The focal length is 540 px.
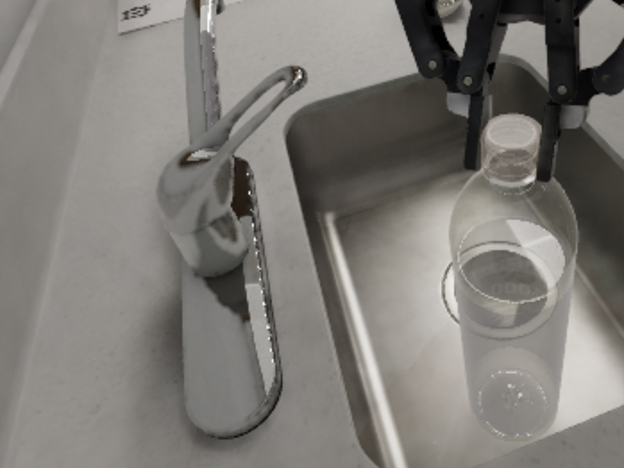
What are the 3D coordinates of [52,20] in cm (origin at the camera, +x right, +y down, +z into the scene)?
(-27.8, -23.7, 62.6)

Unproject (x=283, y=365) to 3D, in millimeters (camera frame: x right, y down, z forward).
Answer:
(-15, 83, 373)

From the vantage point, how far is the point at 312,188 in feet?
2.126

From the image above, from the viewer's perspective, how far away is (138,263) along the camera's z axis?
18.42 inches

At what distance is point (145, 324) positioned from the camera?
1.397 feet

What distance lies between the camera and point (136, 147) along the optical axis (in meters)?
0.578

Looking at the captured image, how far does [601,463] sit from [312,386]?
6.75 inches

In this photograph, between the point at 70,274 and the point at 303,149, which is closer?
the point at 70,274

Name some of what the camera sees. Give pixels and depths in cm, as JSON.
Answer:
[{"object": "water bottle", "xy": [510, 397], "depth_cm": 36.9}, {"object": "faucet base plate", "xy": [222, 338], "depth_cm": 37.8}, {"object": "faucet lever handle", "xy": [183, 193], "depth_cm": 35.6}, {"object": "faucet spout", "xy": [201, 13], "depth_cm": 44.0}]

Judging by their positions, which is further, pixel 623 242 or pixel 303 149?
pixel 303 149

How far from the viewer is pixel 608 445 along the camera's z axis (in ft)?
0.938

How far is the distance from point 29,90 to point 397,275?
391 millimetres

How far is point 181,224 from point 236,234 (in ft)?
0.144

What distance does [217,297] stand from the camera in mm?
398

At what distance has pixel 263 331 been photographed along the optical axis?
0.375 meters

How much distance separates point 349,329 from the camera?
1.793 feet

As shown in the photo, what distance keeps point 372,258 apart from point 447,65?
374mm
